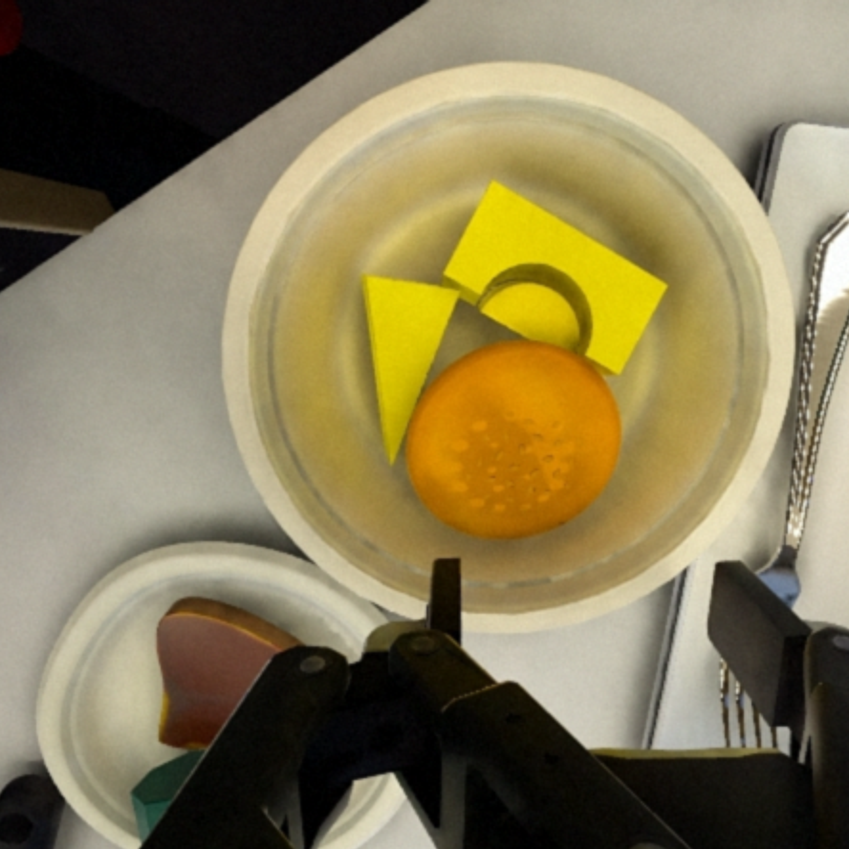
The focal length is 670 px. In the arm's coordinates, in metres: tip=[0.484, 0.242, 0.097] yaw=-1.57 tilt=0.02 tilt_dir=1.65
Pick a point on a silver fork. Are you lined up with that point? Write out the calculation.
Silver fork: at (840, 245)
Spot straight below the gripper: (556, 517)
Error right in the picture ≈ 0.086 m
Error up in the picture ≈ 0.088 m
Picture right, in the arm's axes = (cos(yaw), sin(yaw)) = (cos(-1.57), sin(-1.57)) = (0.001, -1.000)
Picture up, in the arm's axes = (-sin(yaw), cos(yaw)) = (1.000, 0.001)
Move = error right × picture right + error up × picture up = 0.086 × (0.001, -1.000) + 0.088 × (1.000, 0.001) = (0.088, -0.086) m
Goal = tip + move = (0.484, 0.242) + (0.088, -0.086) = (0.572, 0.156) m
Length of the move = √(0.088² + (-0.086)²) = 0.123 m
Lined up (within 0.02 m)? 0.123 ≥ 0.02, so no
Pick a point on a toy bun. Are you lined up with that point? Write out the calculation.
Toy bun: at (513, 454)
Spot straight below the gripper: (556, 517)
Error right in the picture ≈ -0.016 m
Error up in the picture ≈ 0.024 m
Picture right, in the arm's axes = (cos(yaw), sin(yaw)) = (cos(-1.57), sin(-1.57)) = (0.001, -1.000)
Picture up, in the arm's axes = (-sin(yaw), cos(yaw)) = (1.000, 0.001)
Move = error right × picture right + error up × picture up = -0.016 × (0.001, -1.000) + 0.024 × (1.000, 0.001) = (0.024, 0.016) m
Goal = tip + move = (0.484, 0.242) + (0.024, 0.016) = (0.508, 0.258) m
Length of the move = √(0.024² + 0.016²) = 0.029 m
Lined up (within 0.02 m)? 0.029 ≥ 0.02, so no
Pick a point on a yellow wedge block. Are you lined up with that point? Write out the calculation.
Yellow wedge block: at (398, 337)
Spot straight below the gripper: (556, 517)
Error right in the picture ≈ -0.051 m
Error up in the picture ≈ 0.057 m
Picture right, in the arm's axes = (cos(yaw), sin(yaw)) = (cos(-1.57), sin(-1.57)) = (0.001, -1.000)
Picture up, in the arm's axes = (-sin(yaw), cos(yaw)) = (1.000, 0.001)
Move = error right × picture right + error up × picture up = -0.051 × (0.001, -1.000) + 0.057 × (1.000, 0.001) = (0.057, 0.051) m
Goal = tip + move = (0.484, 0.242) + (0.057, 0.051) = (0.541, 0.293) m
Length of the move = √(0.057² + 0.051²) = 0.076 m
Lined up (within 0.02 m)? 0.076 ≥ 0.02, so no
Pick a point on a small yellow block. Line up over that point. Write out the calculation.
Small yellow block: at (536, 306)
Spot straight below the gripper: (556, 517)
Error right in the picture ≈ -0.010 m
Error up in the picture ≈ 0.067 m
Picture right, in the arm's axes = (cos(yaw), sin(yaw)) = (cos(-1.57), sin(-1.57)) = (0.001, -1.000)
Picture up, in the arm's axes = (-sin(yaw), cos(yaw)) = (1.000, 0.001)
Move = error right × picture right + error up × picture up = -0.010 × (0.001, -1.000) + 0.067 × (1.000, 0.001) = (0.067, 0.010) m
Goal = tip + move = (0.484, 0.242) + (0.067, 0.010) = (0.551, 0.252) m
Length of the move = √(0.067² + 0.010²) = 0.068 m
Lined up before the move (within 0.02 m)? 0.068 ≥ 0.02, so no
